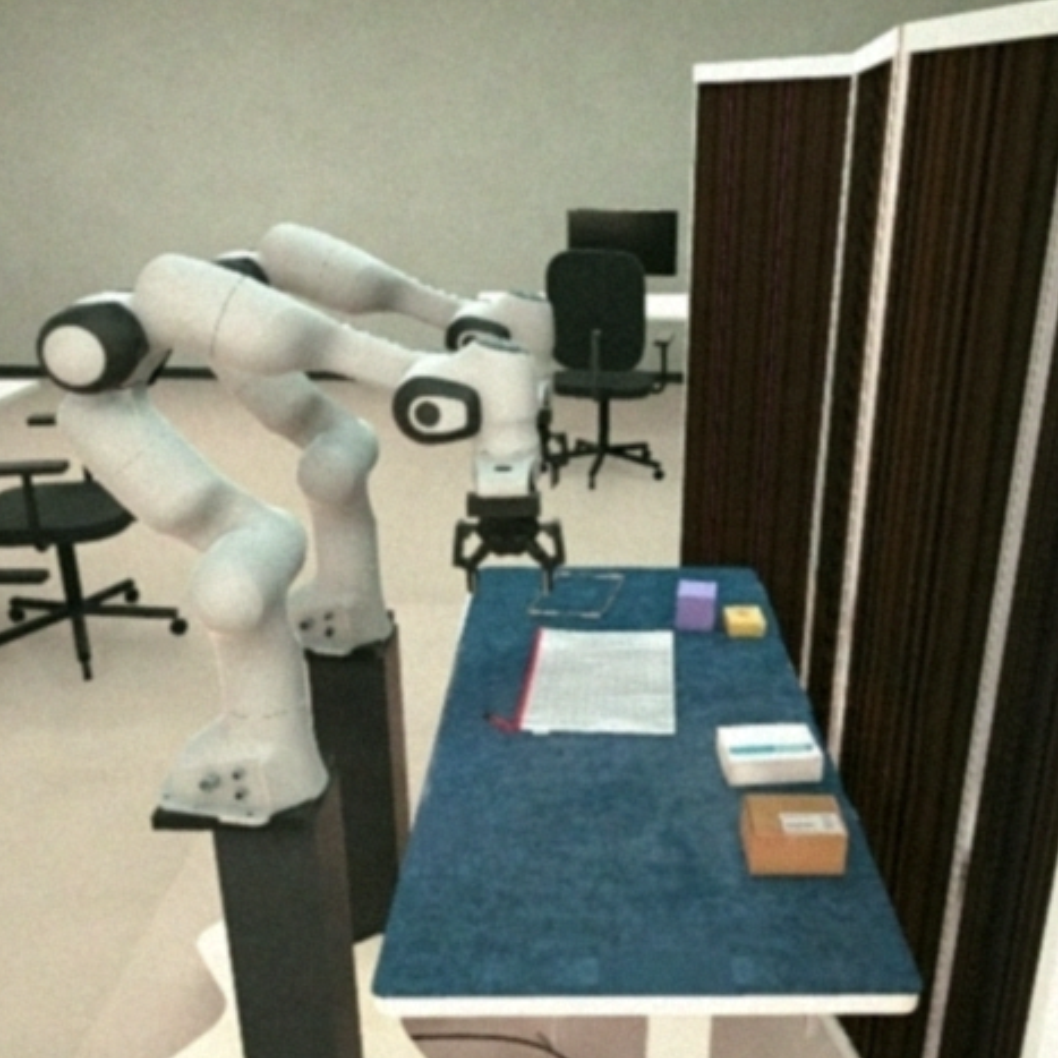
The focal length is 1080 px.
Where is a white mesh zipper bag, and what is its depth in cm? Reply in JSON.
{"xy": [576, 664], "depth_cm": 190.7}
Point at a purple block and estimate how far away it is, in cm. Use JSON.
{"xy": [703, 594], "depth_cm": 204.3}
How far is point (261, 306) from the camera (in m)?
1.26
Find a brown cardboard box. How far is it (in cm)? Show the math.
Location: (816, 850)
Endpoints: (741, 834), (846, 834)
Size in pixels = 846 - 741 = 105 px
Real size: about 13.7 cm
Depth = focal length * real size / size in pixels = 1080 * 13.7 / 105 = 140.9 cm
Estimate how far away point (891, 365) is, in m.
1.56
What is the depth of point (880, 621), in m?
1.65
